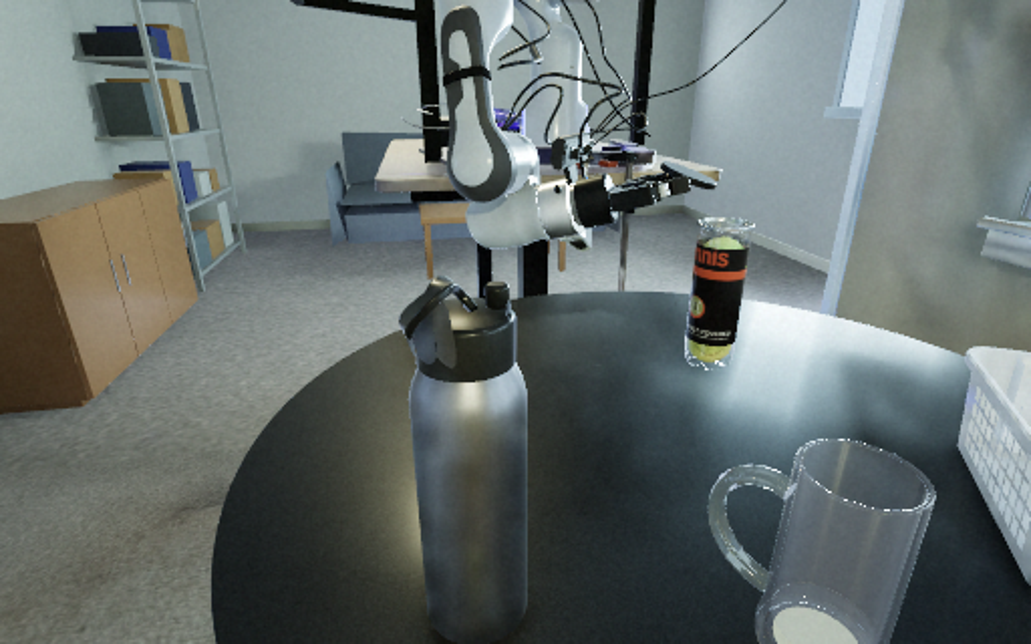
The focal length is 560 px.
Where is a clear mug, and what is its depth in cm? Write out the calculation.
Position in the image: (844, 588)
Edges: (715, 541), (921, 541)
Apparent size = 921 - 715 = 206 px
True size ~ 13.5 cm
Distance = focal length * true size / apparent size = 560 * 13.5 / 206 = 36.7 cm
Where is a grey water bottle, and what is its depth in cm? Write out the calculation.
Position in the image: (486, 502)
Edges: (417, 504), (527, 504)
Apparent size = 527 - 417 = 110 px
True size ~ 7.6 cm
Distance = focal length * true size / apparent size = 560 * 7.6 / 110 = 38.7 cm
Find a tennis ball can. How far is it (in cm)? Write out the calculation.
Position in the image: (719, 246)
Edges: (710, 370), (726, 217)
Apparent size = sqrt((726 - 710)**2 + (370 - 217)**2) = 154 px
True size ~ 22.5 cm
Distance = focal length * true size / apparent size = 560 * 22.5 / 154 = 81.8 cm
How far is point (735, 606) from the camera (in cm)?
44.8
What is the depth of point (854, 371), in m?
0.830
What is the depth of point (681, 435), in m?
0.675
